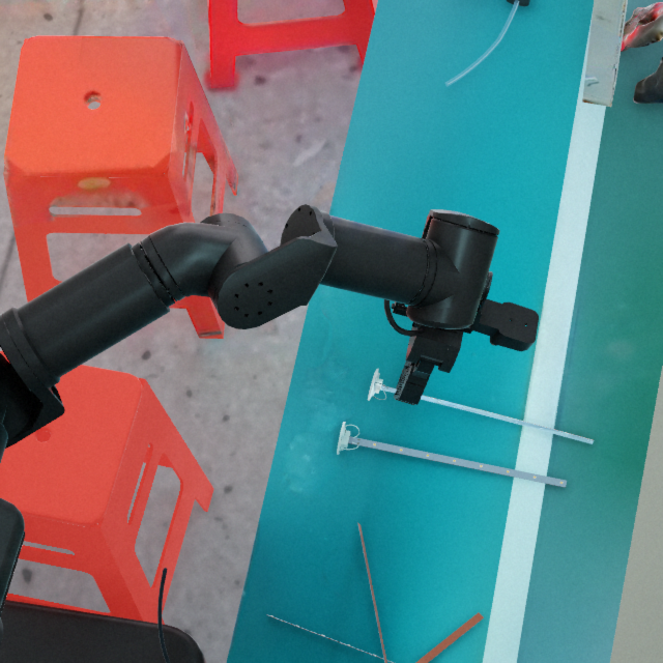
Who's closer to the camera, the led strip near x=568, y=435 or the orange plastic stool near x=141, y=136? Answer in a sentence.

The led strip is in front.

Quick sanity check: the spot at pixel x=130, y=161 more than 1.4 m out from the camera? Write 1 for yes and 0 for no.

1

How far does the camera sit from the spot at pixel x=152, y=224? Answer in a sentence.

I'd say 3.19 m.

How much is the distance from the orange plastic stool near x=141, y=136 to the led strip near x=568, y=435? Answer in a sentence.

My estimate is 0.93 m.

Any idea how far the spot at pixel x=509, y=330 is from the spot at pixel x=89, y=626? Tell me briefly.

About 0.87 m apart.

